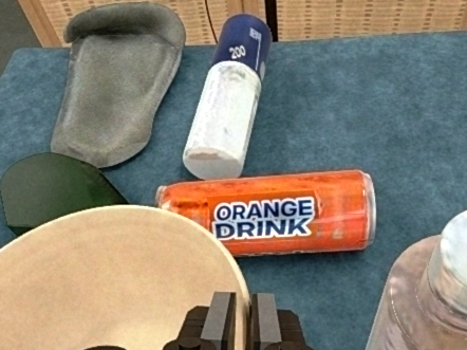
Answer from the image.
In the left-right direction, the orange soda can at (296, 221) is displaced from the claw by 1.2 inches to the right.
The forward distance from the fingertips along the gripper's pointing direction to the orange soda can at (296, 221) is 7.3 inches.
